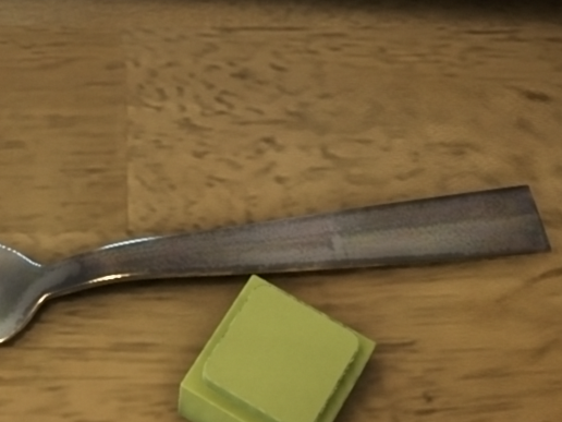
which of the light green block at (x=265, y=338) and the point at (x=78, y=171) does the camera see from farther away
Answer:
the point at (x=78, y=171)
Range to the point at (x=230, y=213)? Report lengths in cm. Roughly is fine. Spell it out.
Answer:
twenty-seven centimetres
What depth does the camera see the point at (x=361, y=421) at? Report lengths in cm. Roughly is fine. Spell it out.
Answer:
twenty-four centimetres
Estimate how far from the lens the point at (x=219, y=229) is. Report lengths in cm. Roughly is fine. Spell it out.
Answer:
twenty-five centimetres
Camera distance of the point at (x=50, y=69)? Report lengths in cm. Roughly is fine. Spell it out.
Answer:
twenty-eight centimetres
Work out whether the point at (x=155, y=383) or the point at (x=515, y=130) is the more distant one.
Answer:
the point at (x=515, y=130)
